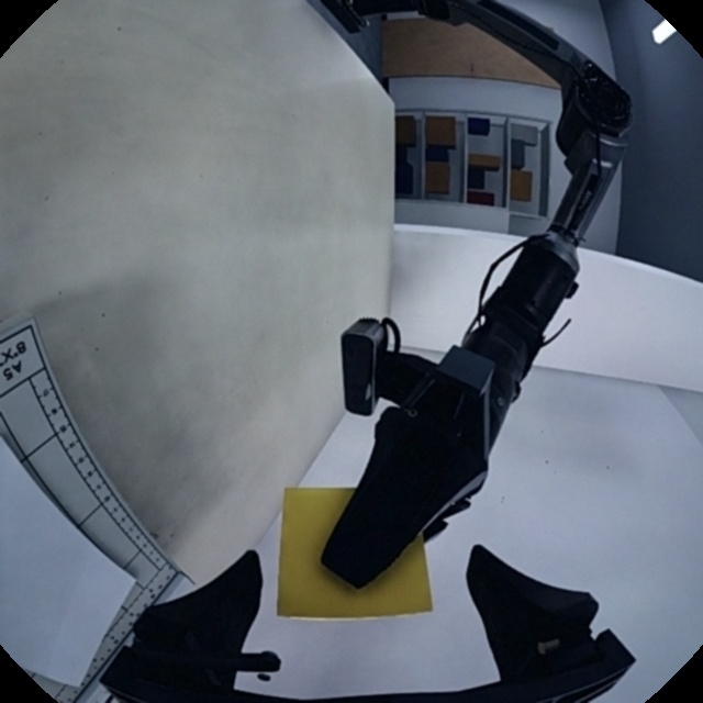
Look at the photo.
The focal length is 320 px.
Operator: the depth at the surface at (282, 609)?
Robot: It's roughly 91 millimeters from the lens.
Operator: Distance from the surface at (282, 609) to the surface at (640, 283)?
Robot: 1002 millimeters
Operator: Tell me the distance from the camera to the surface at (506, 602).
Robot: Maybe 80 millimeters.
Operator: What depth does the camera see the surface at (487, 309) at?
Robot: Estimated at 241 millimeters.
